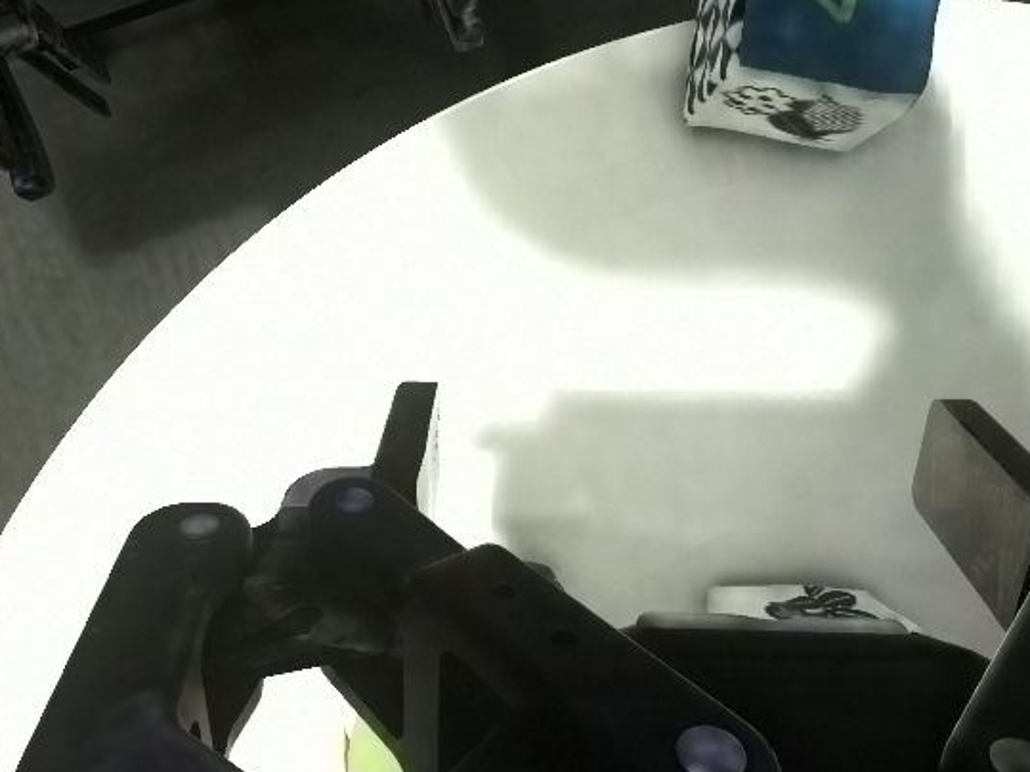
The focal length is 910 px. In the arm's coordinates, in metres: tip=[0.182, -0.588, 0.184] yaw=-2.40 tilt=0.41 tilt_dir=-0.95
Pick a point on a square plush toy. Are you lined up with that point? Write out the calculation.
Square plush toy: pixel (807, 67)
Where the gripper would land: (543, 374)
Gap right in the picture ~ 0.090 m
Gap up in the picture ~ 0.122 m
Picture right, in the arm's axes = (cos(yaw), sin(yaw)) = (cos(-2.40), sin(-2.40)) = (-0.737, -0.675)
Picture up, in the arm's axes = (-sin(yaw), cos(yaw)) = (0.675, -0.737)
Move = gap right * picture right + gap up * picture up = 0.090 * (-0.737, -0.675) + 0.122 * (0.675, -0.737) = (0.016, -0.151) m
New position = tip + move = (0.182, -0.588) + (0.016, -0.151) = (0.198, -0.739) m
Length of the move = sqrt(0.016**2 + (-0.151)**2) = 0.152 m
Lined up (within 0.02 m)? 0.152 >= 0.02, so no
